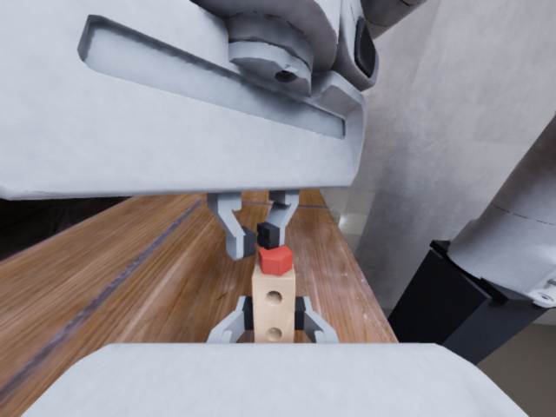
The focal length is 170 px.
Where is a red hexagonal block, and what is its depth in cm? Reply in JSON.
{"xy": [280, 254], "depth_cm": 11.5}
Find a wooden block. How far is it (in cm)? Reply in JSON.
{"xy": [272, 310], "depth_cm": 11.6}
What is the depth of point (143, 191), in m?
0.064
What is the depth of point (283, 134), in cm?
9.8
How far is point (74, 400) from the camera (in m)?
0.068
